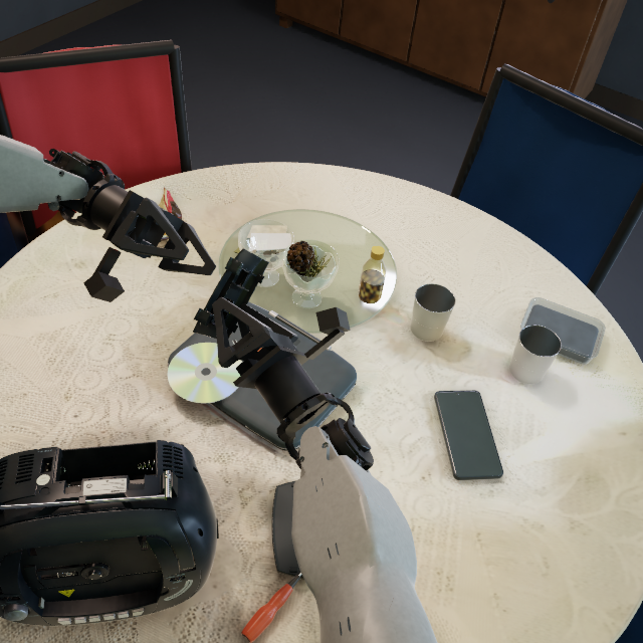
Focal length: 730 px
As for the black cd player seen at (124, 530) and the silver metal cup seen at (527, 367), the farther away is the silver metal cup.
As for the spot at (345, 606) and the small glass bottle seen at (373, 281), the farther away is the small glass bottle seen at (373, 281).
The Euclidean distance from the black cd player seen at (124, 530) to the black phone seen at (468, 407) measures 60 cm.
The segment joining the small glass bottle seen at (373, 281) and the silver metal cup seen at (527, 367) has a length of 30 cm.
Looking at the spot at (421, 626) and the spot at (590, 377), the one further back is the spot at (590, 377).
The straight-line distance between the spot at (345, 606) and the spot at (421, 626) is 7 cm.
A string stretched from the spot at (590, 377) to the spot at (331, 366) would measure 46 cm.
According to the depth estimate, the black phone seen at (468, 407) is 118 cm from the camera.
